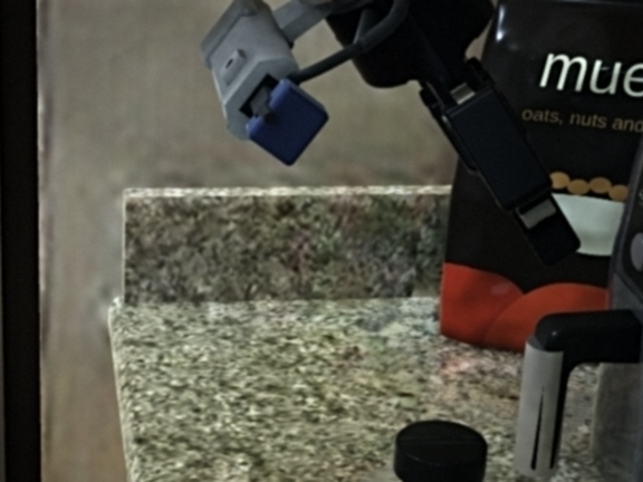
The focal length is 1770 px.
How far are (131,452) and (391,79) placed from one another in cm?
57.1

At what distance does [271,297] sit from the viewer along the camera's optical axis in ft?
5.233

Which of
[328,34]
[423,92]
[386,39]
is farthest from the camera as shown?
[328,34]

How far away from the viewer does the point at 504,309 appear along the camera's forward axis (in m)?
1.500

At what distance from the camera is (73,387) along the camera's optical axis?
162.0cm

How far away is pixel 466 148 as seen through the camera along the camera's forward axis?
83.0 cm

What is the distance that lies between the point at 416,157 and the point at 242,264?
0.602ft

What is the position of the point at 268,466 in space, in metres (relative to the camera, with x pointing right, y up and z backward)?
(-0.040, -0.169, -1.323)

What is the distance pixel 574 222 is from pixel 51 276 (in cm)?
46.6

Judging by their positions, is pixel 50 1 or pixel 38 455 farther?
pixel 38 455

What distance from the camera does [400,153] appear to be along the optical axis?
1582mm

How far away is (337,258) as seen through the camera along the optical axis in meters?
1.591

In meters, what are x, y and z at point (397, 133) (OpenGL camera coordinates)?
(0.068, 0.096, -1.574)

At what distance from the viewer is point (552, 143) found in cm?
144.2

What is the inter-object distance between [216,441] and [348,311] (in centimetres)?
26.8

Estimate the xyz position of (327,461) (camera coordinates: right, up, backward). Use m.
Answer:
(0.005, -0.167, -1.335)

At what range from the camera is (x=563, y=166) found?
4.736ft

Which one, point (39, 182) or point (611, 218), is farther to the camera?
point (39, 182)

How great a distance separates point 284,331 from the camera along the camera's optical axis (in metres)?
1.539

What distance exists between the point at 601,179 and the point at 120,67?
0.418 metres

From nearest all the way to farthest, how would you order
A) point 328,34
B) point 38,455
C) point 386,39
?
point 386,39 < point 328,34 < point 38,455

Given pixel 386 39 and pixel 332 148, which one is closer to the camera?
pixel 386 39

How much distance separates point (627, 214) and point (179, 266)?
0.466 m
